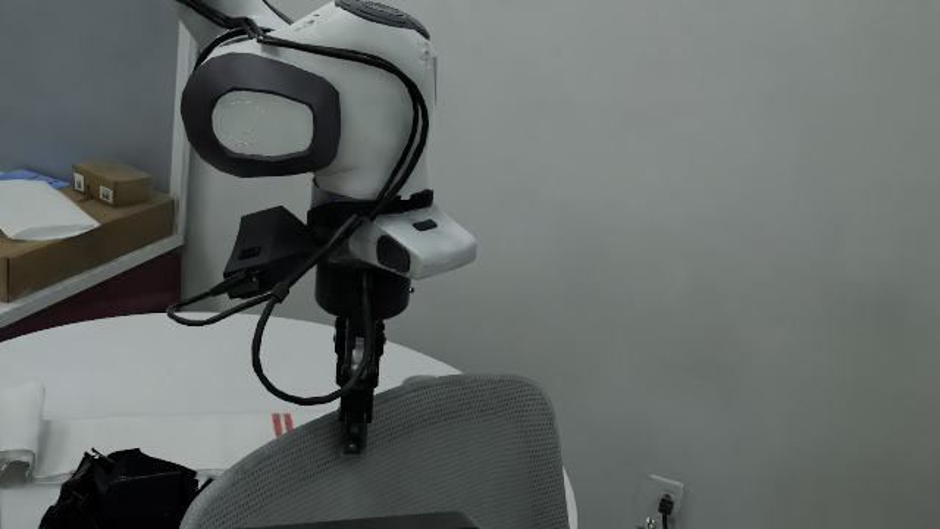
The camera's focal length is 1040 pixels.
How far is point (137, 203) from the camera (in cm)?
196.2
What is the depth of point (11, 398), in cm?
129.5
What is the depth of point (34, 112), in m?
2.105
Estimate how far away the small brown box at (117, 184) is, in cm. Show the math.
Real span ~ 16.0 cm
Edge pixels: (72, 164), (150, 199)
Span in pixels = sqrt((150 - 72)**2 + (199 - 164)**2) = 85 px
Distance from the camera = focal length * real span / span in pixels = 1040 * 16.0 / 85 = 195.8 cm
